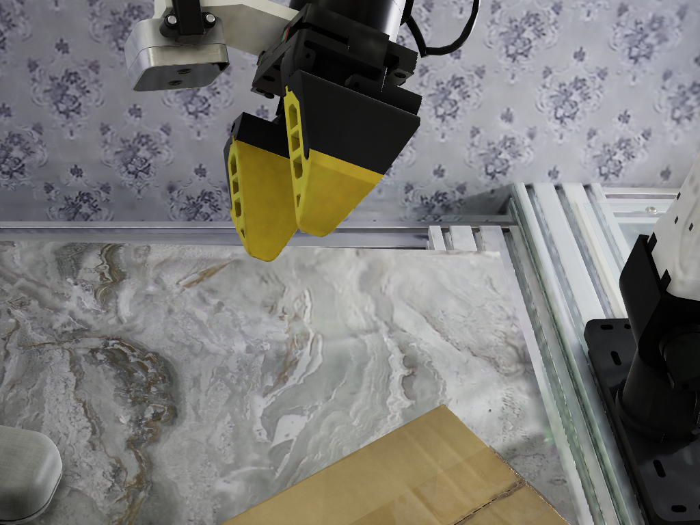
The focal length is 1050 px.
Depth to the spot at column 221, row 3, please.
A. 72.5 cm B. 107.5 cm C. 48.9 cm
C
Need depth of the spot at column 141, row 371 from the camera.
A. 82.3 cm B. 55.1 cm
A
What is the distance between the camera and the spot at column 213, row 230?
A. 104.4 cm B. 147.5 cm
A
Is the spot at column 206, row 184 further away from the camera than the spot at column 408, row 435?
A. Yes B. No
A
